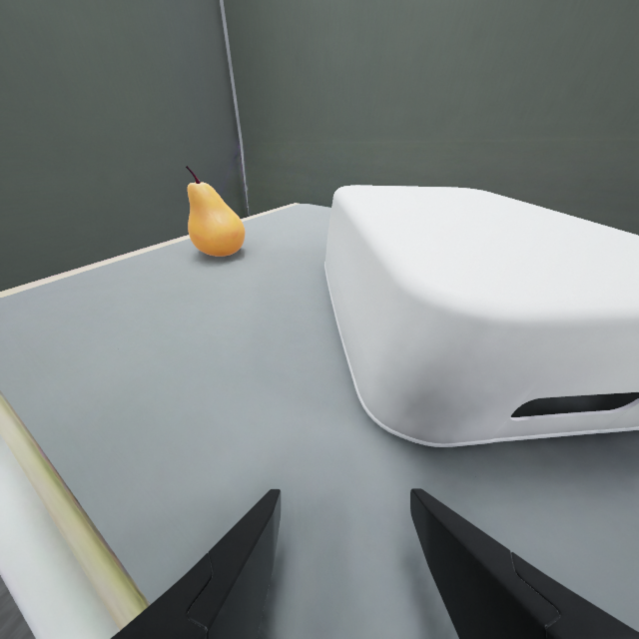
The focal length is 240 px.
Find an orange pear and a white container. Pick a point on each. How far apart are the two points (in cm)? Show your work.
Orange pear: pixel (208, 214), depth: about 29.5 cm
White container: pixel (499, 273), depth: about 10.7 cm
Offset in the image plane: about 24.6 cm
Depth offset = 29.5 - 10.7 = 18.8 cm
Total distance = sqrt(offset in the image plane^2 + depth offset^2) = sqrt(24.6^2 + 18.8^2) = 31.0 cm
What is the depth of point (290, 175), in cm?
128.5
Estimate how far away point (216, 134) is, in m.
1.251
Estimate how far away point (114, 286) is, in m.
0.267
